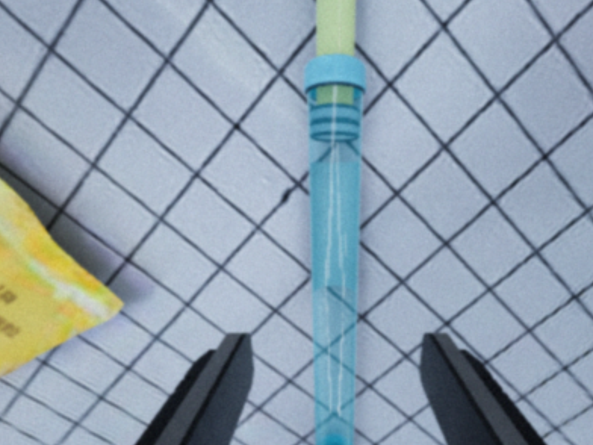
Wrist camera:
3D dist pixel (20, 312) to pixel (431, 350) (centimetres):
21.6
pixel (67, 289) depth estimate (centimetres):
16.0
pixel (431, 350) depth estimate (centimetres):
6.8
